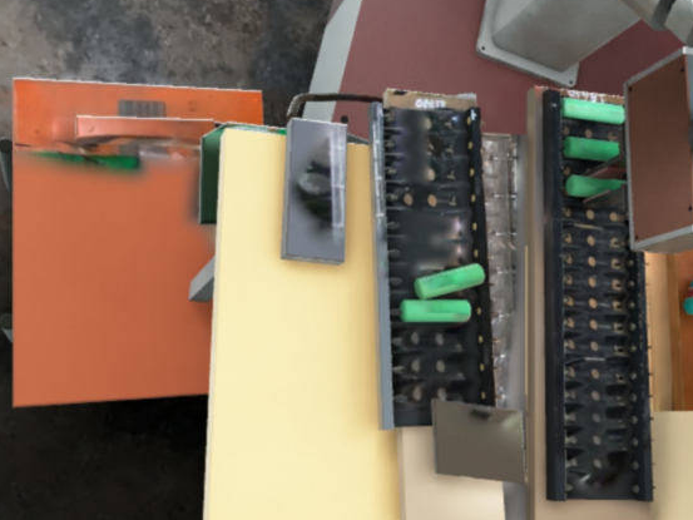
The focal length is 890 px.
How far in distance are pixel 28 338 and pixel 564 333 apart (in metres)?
0.719

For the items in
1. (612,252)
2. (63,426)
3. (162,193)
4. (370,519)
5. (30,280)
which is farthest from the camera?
(63,426)

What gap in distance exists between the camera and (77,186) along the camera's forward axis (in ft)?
4.054

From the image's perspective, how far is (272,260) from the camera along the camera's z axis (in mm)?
807

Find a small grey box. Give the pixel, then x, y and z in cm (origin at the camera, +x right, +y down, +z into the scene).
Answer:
(305, 153), at (-3.8, -9.7, 81.1)

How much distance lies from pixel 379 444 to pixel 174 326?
527 mm

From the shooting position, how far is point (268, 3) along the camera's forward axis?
1.654m

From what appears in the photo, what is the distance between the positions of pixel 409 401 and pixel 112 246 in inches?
23.98

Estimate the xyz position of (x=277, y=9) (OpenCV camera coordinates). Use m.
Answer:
(-0.128, -0.466, 1.657)

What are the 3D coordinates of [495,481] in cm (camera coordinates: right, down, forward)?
(13.3, 19.8, 79.3)

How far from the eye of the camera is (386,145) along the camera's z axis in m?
0.817

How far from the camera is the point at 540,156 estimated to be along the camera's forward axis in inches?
34.12

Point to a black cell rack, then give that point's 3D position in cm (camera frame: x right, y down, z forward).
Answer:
(454,435), at (9.3, 15.1, 76.6)

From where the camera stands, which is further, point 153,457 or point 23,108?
point 153,457

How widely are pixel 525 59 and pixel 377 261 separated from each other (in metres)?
0.763

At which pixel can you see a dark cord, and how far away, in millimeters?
[376, 99], 925 millimeters

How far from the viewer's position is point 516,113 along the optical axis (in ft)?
4.667

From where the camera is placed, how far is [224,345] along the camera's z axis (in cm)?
78.1

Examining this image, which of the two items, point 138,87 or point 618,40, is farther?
point 618,40

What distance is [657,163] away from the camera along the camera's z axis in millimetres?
733
